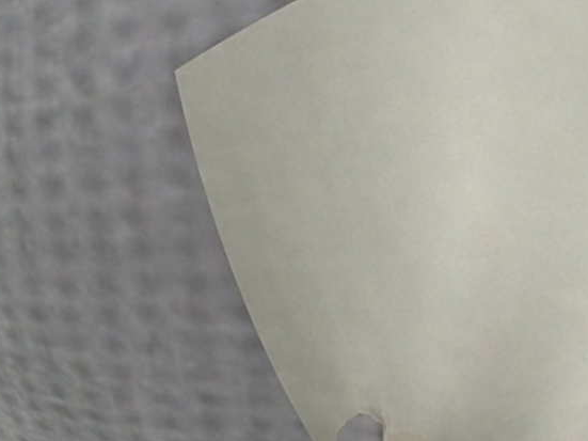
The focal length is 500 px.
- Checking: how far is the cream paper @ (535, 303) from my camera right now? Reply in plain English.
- The depth of the cream paper @ (535, 303) is 0.092 m.
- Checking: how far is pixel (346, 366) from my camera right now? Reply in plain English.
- The depth of pixel (346, 366) is 0.105 m.
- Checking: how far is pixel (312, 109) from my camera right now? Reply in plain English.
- The depth of pixel (312, 109) is 0.090 m.
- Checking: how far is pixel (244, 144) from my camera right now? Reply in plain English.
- The depth of pixel (244, 144) is 0.094 m.
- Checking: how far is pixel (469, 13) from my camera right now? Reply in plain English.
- The depth of pixel (469, 13) is 0.079 m.
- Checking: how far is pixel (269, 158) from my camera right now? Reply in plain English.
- The depth of pixel (269, 158) is 0.094 m.
